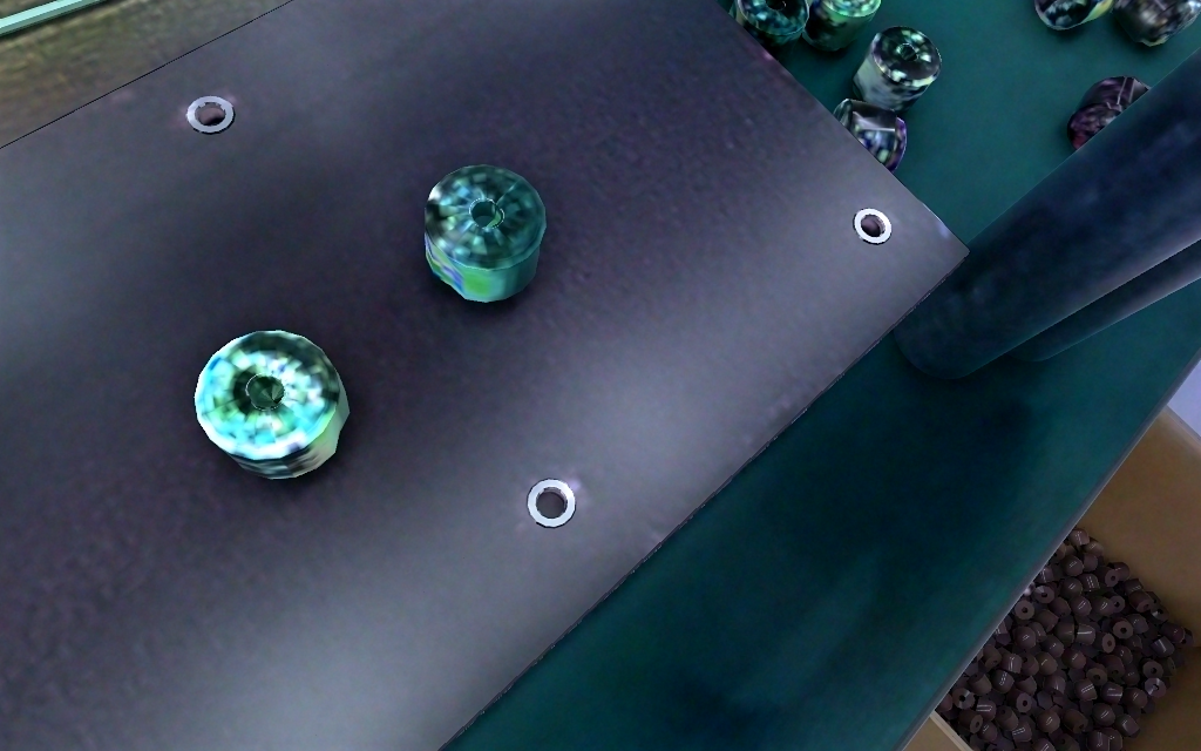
The small green cylinder at [477, 242] is approximately 1.8 centimeters in width.
Width-wise, the small short cylinder at [243, 410] comes in at 1.8 centimeters.
